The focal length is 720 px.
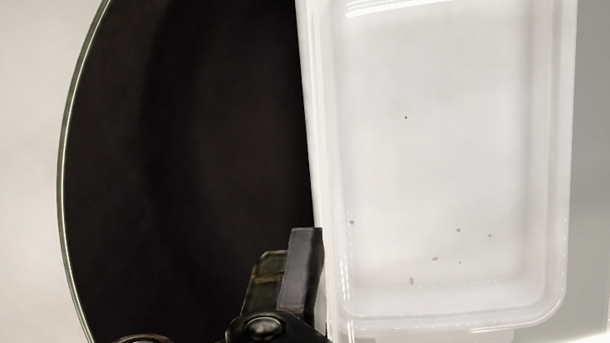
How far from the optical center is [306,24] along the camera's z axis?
0.26m

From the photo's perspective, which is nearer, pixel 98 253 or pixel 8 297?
pixel 98 253

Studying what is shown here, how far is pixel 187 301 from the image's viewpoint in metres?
0.28

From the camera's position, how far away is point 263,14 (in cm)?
27.5

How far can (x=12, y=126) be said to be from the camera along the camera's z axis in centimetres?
29.8

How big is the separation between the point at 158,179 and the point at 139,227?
1.09 inches

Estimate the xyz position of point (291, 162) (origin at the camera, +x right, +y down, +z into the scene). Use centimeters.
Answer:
(-0.6, -0.4, 29.5)

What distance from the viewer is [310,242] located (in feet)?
0.47

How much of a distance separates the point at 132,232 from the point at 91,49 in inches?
3.42

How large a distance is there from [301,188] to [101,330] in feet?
0.37

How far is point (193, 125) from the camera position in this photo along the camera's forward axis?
287 mm

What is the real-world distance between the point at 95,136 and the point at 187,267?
3.61 inches

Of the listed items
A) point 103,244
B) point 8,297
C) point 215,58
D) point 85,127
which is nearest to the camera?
point 85,127

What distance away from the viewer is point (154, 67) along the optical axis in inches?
10.24

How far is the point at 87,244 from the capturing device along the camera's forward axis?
0.690ft

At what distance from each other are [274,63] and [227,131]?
0.03 m

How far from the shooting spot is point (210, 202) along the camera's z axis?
0.978 ft

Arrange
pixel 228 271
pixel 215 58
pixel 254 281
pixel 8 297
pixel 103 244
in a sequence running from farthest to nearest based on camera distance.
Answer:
pixel 8 297 → pixel 228 271 → pixel 215 58 → pixel 103 244 → pixel 254 281

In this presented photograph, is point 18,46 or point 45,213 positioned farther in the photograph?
point 45,213

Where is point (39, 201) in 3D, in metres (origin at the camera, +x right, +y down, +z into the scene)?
(-0.113, 0.013, 0.309)

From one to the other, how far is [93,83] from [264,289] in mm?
90

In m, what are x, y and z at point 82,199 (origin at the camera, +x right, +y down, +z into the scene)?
(-0.063, 0.008, 0.206)

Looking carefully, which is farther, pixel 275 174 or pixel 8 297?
pixel 8 297
